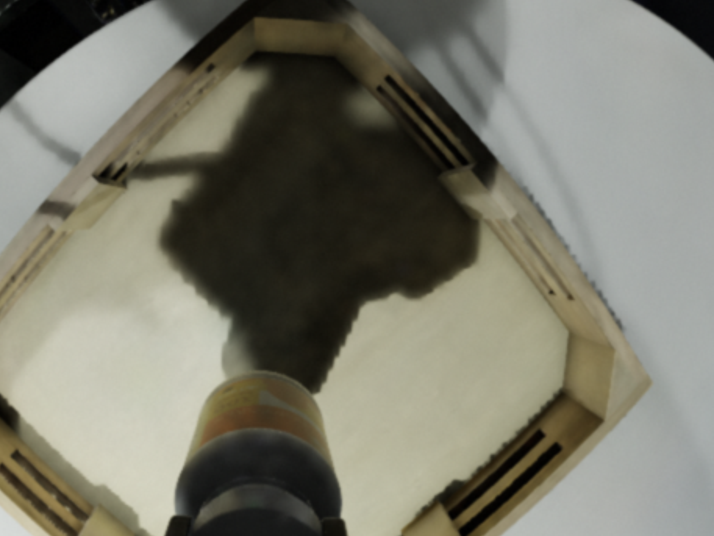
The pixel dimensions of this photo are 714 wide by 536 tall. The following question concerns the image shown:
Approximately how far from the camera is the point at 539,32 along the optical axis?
29.6 cm

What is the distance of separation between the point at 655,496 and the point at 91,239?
0.422 metres

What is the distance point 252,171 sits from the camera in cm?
27.3

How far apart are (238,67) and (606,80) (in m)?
0.224

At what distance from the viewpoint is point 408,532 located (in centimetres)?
29.8

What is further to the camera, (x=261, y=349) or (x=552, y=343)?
(x=552, y=343)

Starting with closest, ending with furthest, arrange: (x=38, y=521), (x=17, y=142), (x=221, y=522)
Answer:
(x=221, y=522) → (x=38, y=521) → (x=17, y=142)

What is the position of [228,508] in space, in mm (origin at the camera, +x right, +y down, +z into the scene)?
(-34, 65, 132)

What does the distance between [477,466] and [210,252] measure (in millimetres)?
202

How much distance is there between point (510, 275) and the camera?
0.301 meters

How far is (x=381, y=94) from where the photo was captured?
0.270m

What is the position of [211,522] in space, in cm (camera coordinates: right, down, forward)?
(-3.8, 6.9, 13.0)

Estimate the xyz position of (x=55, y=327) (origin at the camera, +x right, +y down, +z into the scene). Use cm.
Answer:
(-16.5, 3.0, 26.2)

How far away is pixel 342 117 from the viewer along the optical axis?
0.278m

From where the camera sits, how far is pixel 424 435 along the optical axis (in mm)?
301

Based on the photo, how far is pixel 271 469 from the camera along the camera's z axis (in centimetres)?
15.4

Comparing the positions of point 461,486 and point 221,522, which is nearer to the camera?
point 221,522

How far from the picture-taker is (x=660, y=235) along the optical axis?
320 mm

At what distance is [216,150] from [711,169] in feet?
1.083

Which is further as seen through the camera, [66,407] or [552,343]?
[552,343]

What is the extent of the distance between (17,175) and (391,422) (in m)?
0.255

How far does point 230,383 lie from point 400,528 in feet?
0.539

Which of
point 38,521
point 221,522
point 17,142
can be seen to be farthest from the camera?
point 17,142
